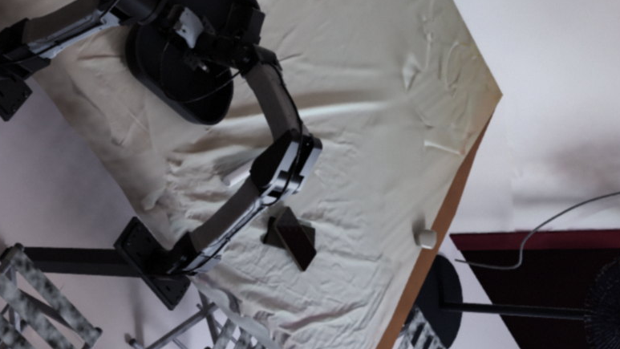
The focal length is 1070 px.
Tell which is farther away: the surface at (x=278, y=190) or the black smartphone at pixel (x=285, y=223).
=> The black smartphone at pixel (x=285, y=223).
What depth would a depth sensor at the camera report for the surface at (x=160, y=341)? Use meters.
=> 2.89 m.
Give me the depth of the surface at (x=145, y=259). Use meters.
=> 2.20 m.
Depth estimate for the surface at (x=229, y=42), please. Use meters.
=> 2.18 m.
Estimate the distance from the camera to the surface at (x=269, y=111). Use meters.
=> 2.07 m.
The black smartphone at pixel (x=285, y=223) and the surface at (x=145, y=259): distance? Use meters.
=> 0.45 m.
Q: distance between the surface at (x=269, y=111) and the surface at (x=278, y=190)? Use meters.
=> 0.16 m.
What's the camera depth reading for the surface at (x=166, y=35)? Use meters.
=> 2.24 m.
